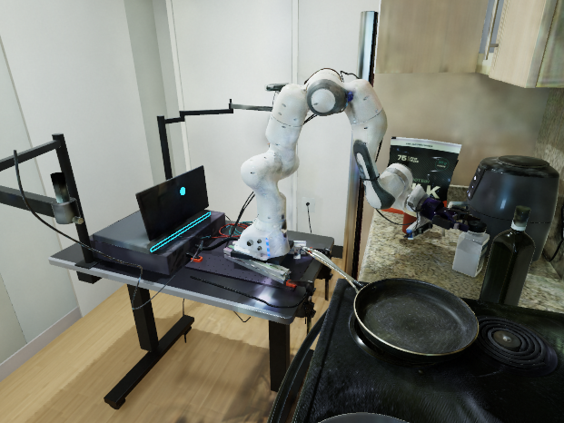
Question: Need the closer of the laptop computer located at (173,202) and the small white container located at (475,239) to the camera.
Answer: the small white container

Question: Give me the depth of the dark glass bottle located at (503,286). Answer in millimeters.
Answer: 918 mm

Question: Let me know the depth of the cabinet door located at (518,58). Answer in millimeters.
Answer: 815 mm

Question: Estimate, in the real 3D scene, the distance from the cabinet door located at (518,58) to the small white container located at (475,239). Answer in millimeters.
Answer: 523 mm

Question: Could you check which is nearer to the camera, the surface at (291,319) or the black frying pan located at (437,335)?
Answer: the black frying pan located at (437,335)

